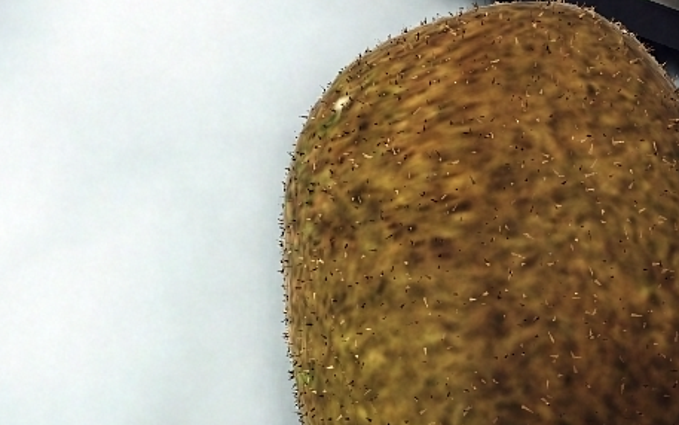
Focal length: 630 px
how far away is the kiwi at pixel [598, 238] from the camera in this shot
Measure in inches.
2.3 in
The surface at [31, 199] — depth, in inches?
4.6 in
What is the depth value of the surface at [428, 223], in inches?
2.4 in
Check: the surface at [410, 317] nearer than 1 in to camera? True or false?
False
I want to know how far the kiwi at pixel [598, 238] is from the surface at [428, 223]. Measure in inches.
0.6 in
In terms of depth, which comes first from the camera: the surface at [589, 323] or the surface at [394, 39]?
The surface at [589, 323]
Depth of the surface at [397, 220] from the viewer, in inches?
2.5 in
Quick one: depth of the surface at [598, 204], in inches?
2.3 in
